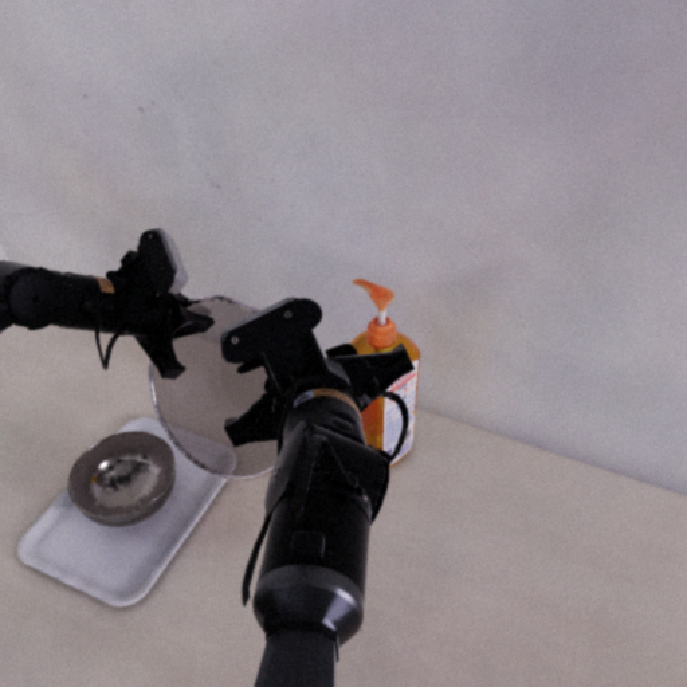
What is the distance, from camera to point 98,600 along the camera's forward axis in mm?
809

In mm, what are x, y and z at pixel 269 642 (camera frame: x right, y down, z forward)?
(-35, 140, 314)

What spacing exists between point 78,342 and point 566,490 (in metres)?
0.830

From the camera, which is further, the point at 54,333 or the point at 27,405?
the point at 54,333

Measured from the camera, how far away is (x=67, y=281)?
0.649 metres

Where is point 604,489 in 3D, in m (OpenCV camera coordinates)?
(0.357, 0.199, 0.912)

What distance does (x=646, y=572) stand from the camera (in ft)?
2.693

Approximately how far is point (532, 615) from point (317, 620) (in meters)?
0.556

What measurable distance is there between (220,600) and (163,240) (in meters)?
0.434

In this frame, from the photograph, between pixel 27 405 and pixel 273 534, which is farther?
pixel 27 405

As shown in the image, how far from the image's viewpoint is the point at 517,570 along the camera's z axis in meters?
0.826

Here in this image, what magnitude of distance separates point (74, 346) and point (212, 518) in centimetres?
45.2

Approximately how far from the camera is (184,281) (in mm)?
688

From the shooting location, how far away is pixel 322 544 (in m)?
0.332

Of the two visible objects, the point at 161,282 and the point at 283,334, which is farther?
the point at 161,282

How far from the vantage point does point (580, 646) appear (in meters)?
0.756

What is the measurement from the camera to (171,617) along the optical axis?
0.791m
